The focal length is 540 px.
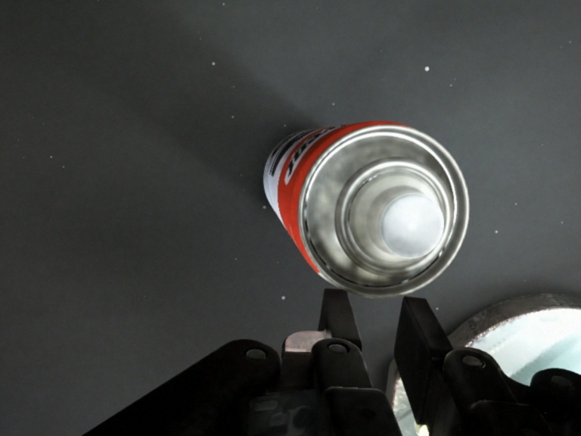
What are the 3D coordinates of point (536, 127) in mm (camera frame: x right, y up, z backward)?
(132, 49, -289)

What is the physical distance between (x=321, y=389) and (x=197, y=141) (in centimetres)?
20.7

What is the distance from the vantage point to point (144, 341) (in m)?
0.324

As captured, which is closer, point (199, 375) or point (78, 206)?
point (199, 375)

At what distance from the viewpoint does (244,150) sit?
0.293 meters

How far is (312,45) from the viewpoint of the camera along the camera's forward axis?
0.913ft

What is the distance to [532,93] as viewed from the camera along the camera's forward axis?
0.933 ft

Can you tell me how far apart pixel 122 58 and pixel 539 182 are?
0.235m

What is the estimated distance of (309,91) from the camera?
285mm

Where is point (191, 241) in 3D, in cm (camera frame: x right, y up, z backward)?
(-5.6, -1.3, -30.7)

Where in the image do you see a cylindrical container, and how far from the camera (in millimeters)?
[393,233], 130 millimeters

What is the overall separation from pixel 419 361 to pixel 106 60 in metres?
0.225

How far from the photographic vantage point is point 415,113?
287 mm

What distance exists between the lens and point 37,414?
1.107 feet

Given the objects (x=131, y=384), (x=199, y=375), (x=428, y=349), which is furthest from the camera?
(x=131, y=384)

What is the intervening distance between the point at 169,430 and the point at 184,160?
218 millimetres

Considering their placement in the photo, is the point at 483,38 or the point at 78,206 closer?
the point at 483,38

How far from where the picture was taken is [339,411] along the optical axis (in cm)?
9.4
